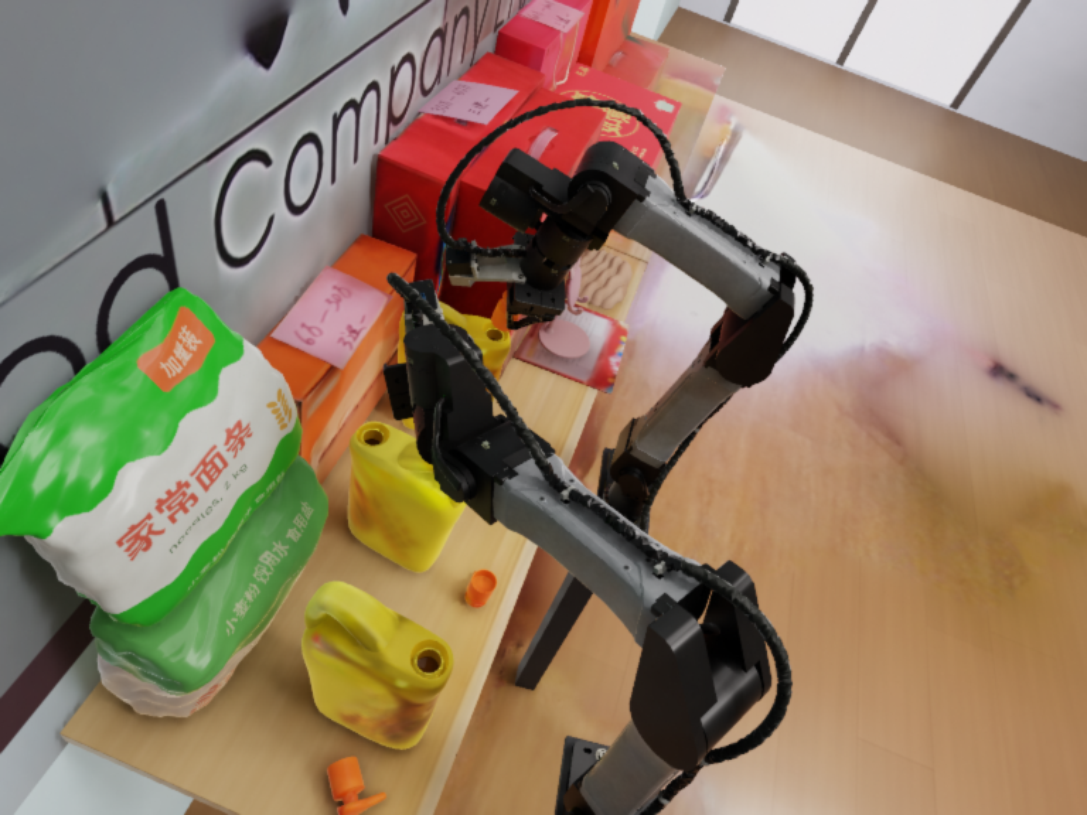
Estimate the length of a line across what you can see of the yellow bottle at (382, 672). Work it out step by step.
Real size ≈ 14.7 cm
Edge pixels: (303, 633), (437, 700)
Apparent size = sqrt((437 - 303)^2 + (700 - 633)^2) = 150 px
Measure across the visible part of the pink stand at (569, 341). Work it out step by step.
Real size ≈ 9.5 cm
Edge pixels: (540, 327), (587, 350)
Apparent size = sqrt((587 - 540)^2 + (350 - 327)^2) = 52 px
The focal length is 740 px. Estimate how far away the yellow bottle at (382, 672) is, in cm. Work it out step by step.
Depth = focal length * real size / apparent size = 740 * 14.7 / 150 = 72.5 cm
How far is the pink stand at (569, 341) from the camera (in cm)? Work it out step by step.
Depth = focal length * real size / apparent size = 740 * 9.5 / 52 = 135.2 cm
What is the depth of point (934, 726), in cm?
180.2
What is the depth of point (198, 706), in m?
0.784
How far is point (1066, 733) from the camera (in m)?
1.876
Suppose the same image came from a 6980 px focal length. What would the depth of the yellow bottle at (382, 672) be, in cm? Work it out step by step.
Depth = focal length * real size / apparent size = 6980 * 14.7 / 150 = 684.0 cm
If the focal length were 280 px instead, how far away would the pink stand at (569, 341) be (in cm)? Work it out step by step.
Depth = focal length * real size / apparent size = 280 * 9.5 / 52 = 51.2 cm
